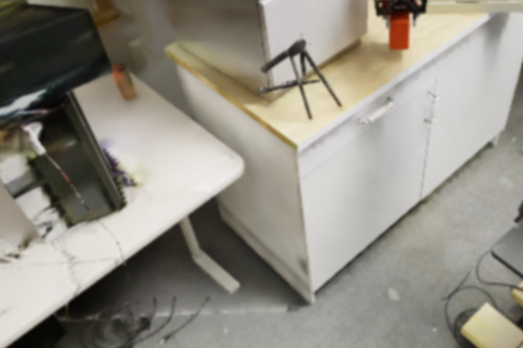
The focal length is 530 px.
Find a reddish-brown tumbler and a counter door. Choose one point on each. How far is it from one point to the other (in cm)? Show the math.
Reddish-brown tumbler: pixel (121, 73), depth: about 172.8 cm
Counter door: pixel (343, 202), depth: about 172.5 cm
Gap in the image plane: about 83.5 cm
Depth gap = 172.8 - 172.5 = 0.3 cm
Straight-line distance = sqrt(gap in the image plane^2 + depth gap^2) = sqrt(83.5^2 + 0.3^2) = 83.5 cm
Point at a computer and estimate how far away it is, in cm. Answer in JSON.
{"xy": [57, 127], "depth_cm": 121.9}
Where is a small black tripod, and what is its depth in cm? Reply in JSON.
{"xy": [300, 50], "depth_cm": 125.3}
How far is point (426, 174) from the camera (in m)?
2.083
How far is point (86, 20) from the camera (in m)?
1.157
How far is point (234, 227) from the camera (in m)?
2.250
